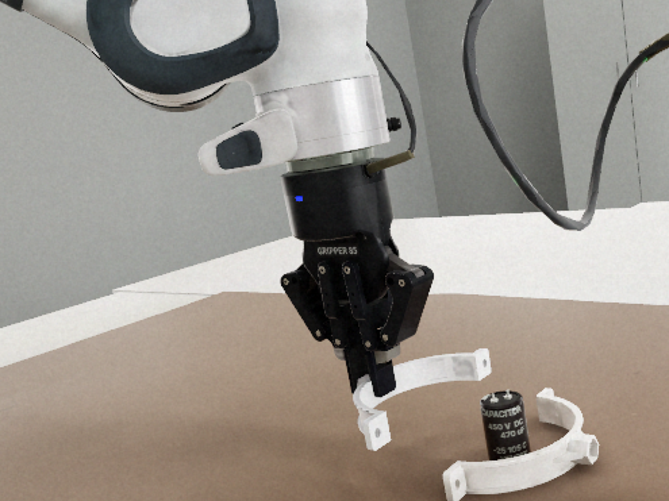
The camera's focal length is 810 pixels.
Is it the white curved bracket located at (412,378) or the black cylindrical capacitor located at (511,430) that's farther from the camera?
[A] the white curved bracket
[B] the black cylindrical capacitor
A
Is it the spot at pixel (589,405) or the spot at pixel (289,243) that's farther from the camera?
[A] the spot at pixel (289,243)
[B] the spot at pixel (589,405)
A
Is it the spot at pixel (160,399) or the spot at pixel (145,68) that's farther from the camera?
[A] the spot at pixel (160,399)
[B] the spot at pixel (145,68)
A
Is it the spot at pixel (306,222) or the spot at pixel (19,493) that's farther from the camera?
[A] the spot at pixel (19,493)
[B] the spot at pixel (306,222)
A
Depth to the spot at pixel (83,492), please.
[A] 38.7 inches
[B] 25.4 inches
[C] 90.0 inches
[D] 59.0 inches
B
